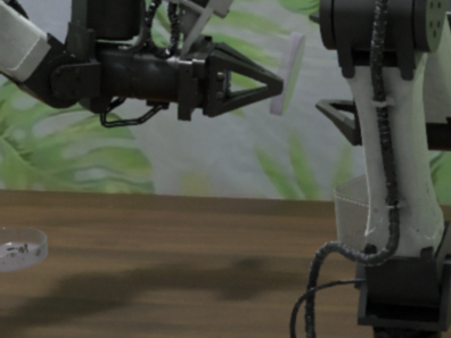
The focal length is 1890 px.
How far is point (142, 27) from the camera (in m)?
1.944
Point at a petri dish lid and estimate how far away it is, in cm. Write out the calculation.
Pixel: (290, 65)
Endpoints: (275, 116), (299, 33)
Span in pixels = √((299 − 275)² + (116 − 33)²) = 86 px
Physical span ≈ 9.0 cm
Depth = focal length × physical span ÷ span in pixels = 1890 × 9.0 ÷ 86 = 197.8 cm
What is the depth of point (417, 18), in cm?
152.5
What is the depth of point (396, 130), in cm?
159.4
